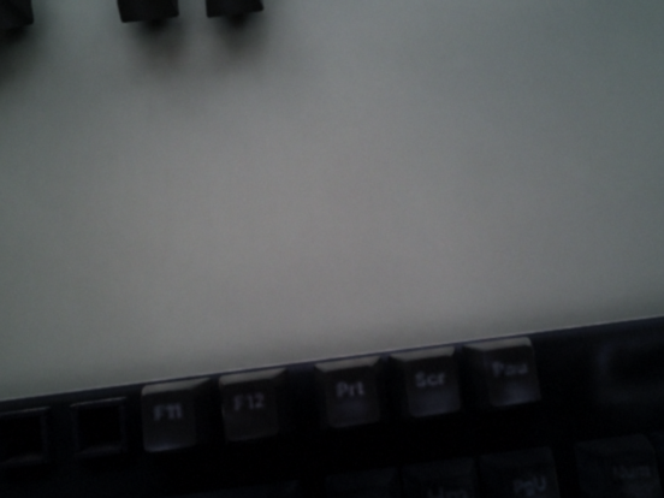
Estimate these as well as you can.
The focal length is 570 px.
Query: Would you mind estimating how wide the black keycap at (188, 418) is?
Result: ~1.8 cm
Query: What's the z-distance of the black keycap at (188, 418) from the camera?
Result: ~13.3 cm
